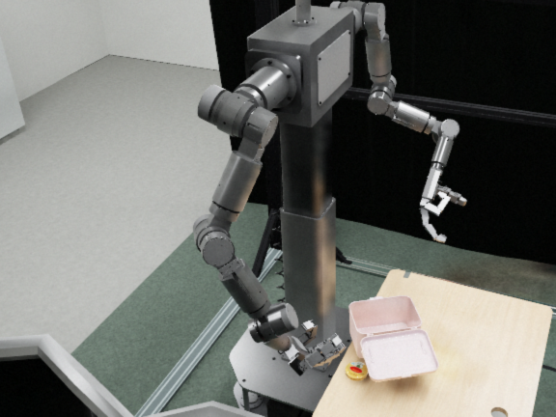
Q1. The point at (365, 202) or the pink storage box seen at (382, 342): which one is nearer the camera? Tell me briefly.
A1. The pink storage box seen at (382, 342) is in front.

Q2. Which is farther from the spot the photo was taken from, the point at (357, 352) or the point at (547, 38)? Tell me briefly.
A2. The point at (547, 38) is deeper.

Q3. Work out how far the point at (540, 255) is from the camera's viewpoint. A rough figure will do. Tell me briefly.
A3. Estimated at 3.4 metres.

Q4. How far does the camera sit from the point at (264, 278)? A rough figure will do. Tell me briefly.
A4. That's 3.4 metres.

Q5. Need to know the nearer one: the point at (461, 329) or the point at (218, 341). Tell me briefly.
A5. The point at (461, 329) sits closer.

